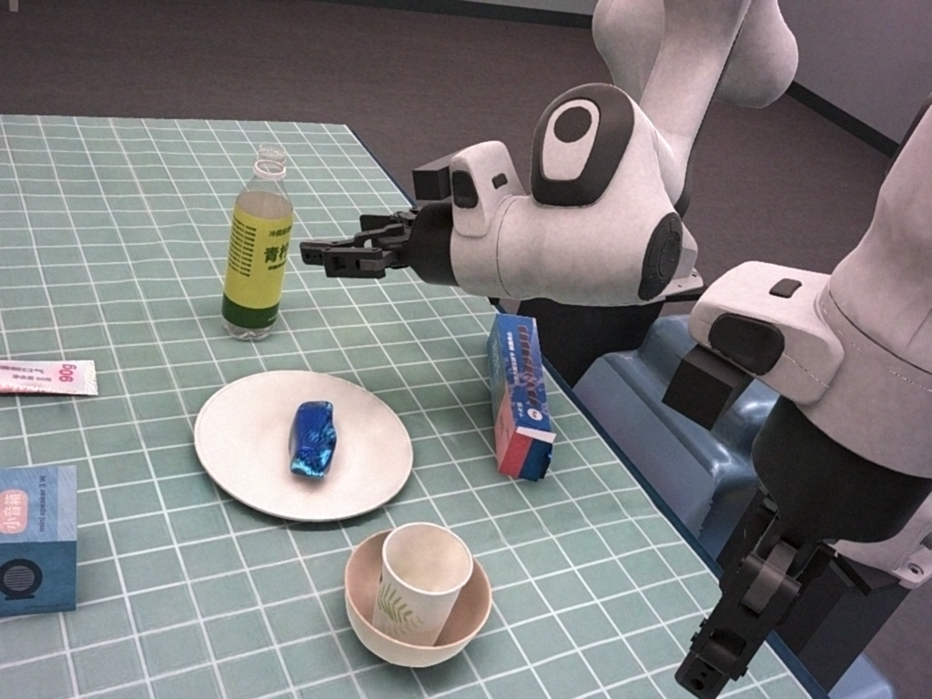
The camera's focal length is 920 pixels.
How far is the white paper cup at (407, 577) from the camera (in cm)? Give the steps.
Actual size ~ 6.1 cm
Edges: (382, 565), (454, 601)
Size in the image = sqrt((454 - 382)**2 + (601 - 565)**2) = 80 px
Distance = focal length * actual size / size in the image = 920 * 6.1 / 80 = 70.2 cm
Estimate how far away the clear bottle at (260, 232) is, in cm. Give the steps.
Actual size ~ 21.1 cm
Edges: (247, 338), (272, 143)
Size in the image = sqrt((272 - 247)**2 + (338 - 143)**2) = 197 px
Distance = focal length * actual size / size in the image = 920 * 21.1 / 197 = 98.5 cm
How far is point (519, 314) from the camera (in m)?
1.413
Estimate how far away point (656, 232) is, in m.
0.698
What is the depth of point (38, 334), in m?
0.922
